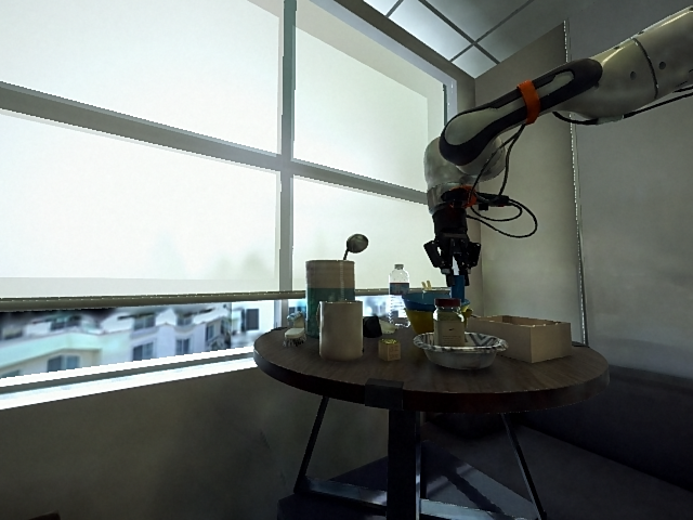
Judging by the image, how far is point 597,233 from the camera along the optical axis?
1.53 meters

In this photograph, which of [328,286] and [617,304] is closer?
[328,286]

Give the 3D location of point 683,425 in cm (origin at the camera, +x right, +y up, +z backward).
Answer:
(133.3, -65.2, -110.7)

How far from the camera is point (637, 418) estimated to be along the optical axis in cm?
120.5

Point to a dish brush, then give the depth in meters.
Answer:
[300,334], 0.622 meters

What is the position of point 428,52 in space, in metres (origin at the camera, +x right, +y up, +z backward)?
(0.548, 1.390, -1.879)

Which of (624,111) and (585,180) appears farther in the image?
(585,180)

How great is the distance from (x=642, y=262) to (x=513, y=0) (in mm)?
1576

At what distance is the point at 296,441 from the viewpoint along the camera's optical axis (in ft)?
3.92

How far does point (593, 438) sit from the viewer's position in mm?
1309

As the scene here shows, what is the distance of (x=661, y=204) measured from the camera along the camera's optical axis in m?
1.34

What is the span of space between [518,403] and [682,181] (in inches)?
67.44

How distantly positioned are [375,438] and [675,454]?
1.20 m

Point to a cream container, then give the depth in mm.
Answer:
(336, 334), 482 mm

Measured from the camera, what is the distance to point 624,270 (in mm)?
1439

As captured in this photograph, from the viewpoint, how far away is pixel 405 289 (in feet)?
2.85

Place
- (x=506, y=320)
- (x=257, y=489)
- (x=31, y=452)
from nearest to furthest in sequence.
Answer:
(x=506, y=320), (x=31, y=452), (x=257, y=489)

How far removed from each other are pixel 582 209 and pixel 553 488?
1.38 metres

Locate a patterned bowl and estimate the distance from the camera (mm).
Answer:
[473, 351], 413 mm

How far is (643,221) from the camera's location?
54.65 inches
